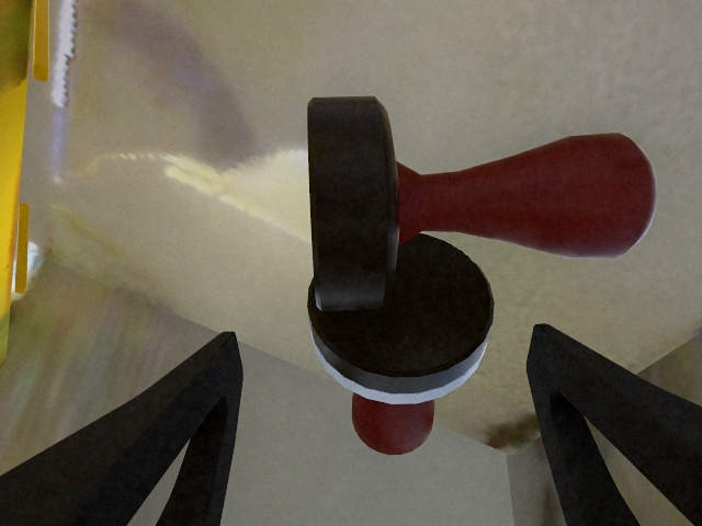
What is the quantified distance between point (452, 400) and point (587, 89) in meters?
0.113

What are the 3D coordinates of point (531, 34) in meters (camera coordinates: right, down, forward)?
(0.037, -0.047, 0.103)

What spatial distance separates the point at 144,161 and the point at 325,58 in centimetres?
5.6

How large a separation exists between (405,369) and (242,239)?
6.5 cm

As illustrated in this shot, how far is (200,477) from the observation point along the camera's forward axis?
9.9 centimetres

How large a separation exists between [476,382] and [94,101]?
0.466ft

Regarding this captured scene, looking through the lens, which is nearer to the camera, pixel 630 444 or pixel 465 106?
pixel 630 444

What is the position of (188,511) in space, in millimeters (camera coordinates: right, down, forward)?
(-31, 47, 95)

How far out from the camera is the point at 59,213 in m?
0.145

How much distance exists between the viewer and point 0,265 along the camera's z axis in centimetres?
9.7

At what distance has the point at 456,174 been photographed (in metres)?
0.103

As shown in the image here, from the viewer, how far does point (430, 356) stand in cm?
10.6

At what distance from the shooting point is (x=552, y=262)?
0.138m

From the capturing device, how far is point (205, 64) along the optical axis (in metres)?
0.114

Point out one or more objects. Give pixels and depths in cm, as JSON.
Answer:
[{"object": "red stamp", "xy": [353, 239], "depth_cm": 8.5}]

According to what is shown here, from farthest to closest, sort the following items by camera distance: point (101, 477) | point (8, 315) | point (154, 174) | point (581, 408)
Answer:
point (154, 174)
point (8, 315)
point (581, 408)
point (101, 477)

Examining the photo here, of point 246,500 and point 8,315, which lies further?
point 246,500

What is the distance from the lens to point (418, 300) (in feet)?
0.380
